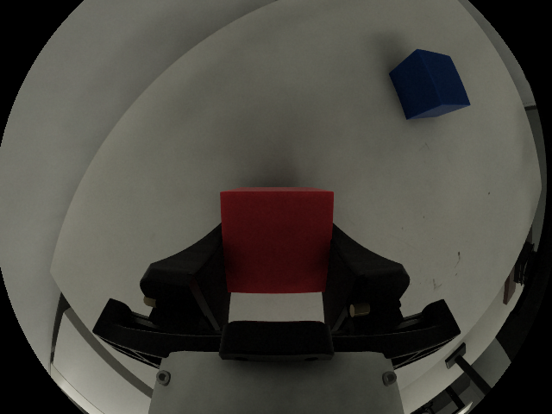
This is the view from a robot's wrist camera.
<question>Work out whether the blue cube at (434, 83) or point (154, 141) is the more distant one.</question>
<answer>point (154, 141)</answer>
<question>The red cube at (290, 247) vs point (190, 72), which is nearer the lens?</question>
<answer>the red cube at (290, 247)</answer>
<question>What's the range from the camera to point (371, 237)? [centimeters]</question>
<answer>15.5 centimeters</answer>
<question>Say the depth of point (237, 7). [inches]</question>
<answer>4.4 inches</answer>
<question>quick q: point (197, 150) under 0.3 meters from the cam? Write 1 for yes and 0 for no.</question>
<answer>1</answer>
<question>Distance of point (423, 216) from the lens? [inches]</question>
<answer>6.0 inches</answer>
